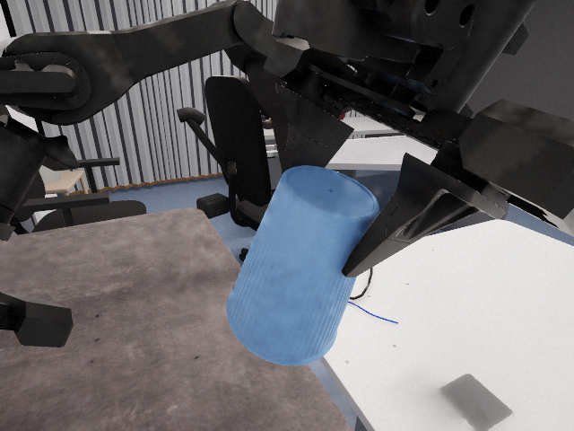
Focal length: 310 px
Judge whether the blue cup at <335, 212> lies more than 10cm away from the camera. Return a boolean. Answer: True
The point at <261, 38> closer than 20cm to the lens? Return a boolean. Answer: False
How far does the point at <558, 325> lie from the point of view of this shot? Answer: Around 50.1cm
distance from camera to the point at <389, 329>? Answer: Around 48.6cm
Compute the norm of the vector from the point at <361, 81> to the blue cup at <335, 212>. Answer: Around 7.6cm
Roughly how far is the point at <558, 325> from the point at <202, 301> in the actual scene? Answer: Around 58.2cm
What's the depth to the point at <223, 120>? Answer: Around 140.5cm
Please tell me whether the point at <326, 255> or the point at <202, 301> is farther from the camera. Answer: The point at <202, 301>
